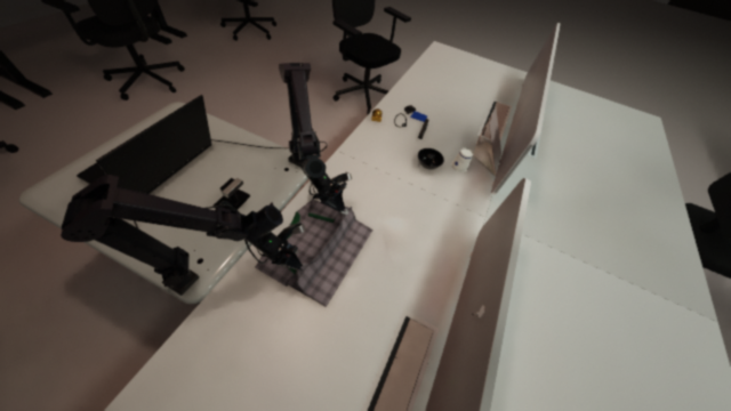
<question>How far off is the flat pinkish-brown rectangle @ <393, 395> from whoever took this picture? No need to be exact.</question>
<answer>Somewhere near 0.75 metres.</answer>
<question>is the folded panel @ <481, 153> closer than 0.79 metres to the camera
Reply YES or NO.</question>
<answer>NO</answer>
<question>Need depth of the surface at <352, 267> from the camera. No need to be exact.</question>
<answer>Somewhere near 0.95 metres.</answer>
